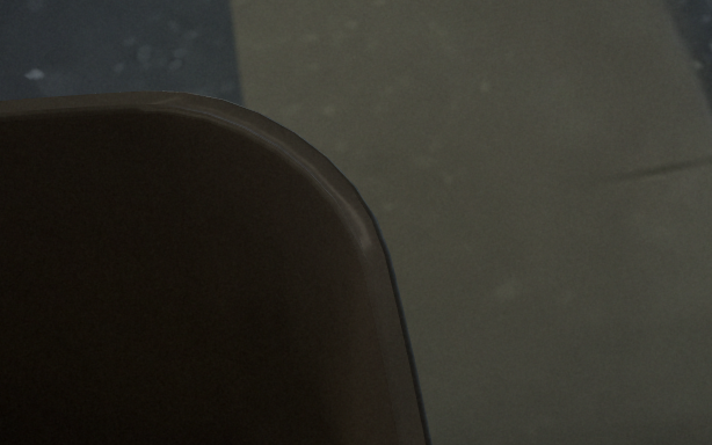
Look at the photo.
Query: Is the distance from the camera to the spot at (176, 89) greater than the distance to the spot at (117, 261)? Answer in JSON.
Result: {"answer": true}
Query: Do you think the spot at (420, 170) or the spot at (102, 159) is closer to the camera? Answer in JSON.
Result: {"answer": "spot at (102, 159)"}
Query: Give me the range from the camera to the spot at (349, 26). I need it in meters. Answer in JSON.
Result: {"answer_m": 0.514}
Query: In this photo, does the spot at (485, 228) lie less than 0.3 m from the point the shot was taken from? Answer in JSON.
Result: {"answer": false}
